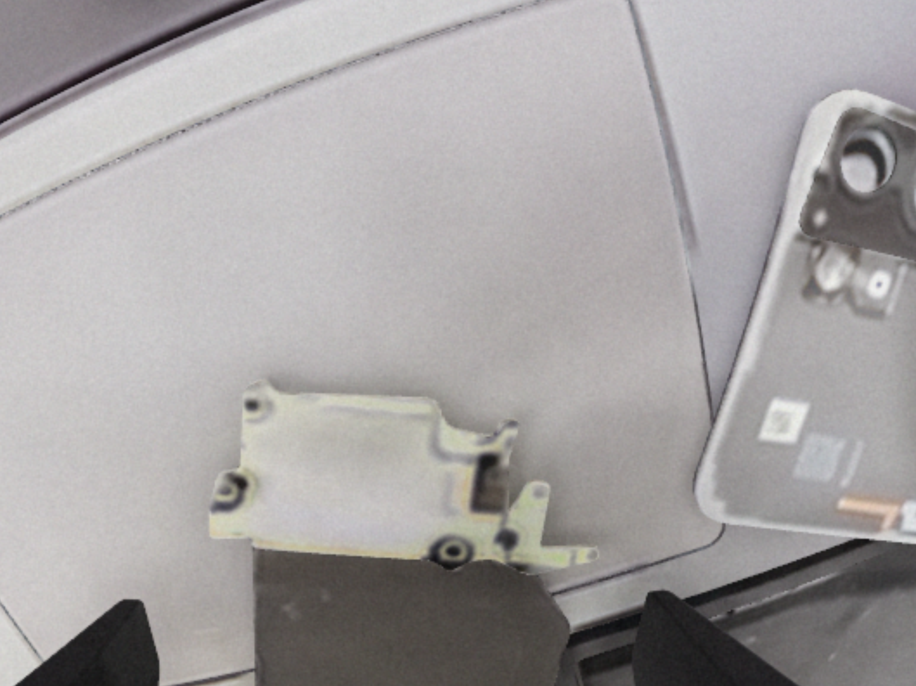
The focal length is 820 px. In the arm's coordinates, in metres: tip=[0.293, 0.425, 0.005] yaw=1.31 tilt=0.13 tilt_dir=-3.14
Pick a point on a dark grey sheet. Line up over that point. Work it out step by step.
Dark grey sheet: at (371, 601)
Spot straight below the gripper: (398, 574)
Offset right in the image ≈ -0.004 m
Offset up in the image ≈ -0.005 m
Image right, in the arm's axes = (cos(yaw), sin(yaw)) = (cos(1.31), sin(1.31)) = (0.258, 0.966)
Image up, in the arm's axes = (-sin(yaw), cos(yaw)) = (-0.966, 0.258)
Move = offset right * image right + offset up * image up = -0.004 * (0.258, 0.966) + (-0.005) * (-0.966, 0.258) = (0.004, -0.005) m
New position = tip + move = (0.293, 0.425) + (0.004, -0.005) = (0.297, 0.420) m
Distance to move = sqrt(0.004^2 + (-0.005)^2) = 0.006 m
Lined up to begin with (within 0.02 m)? 0.006 < 0.02, so yes
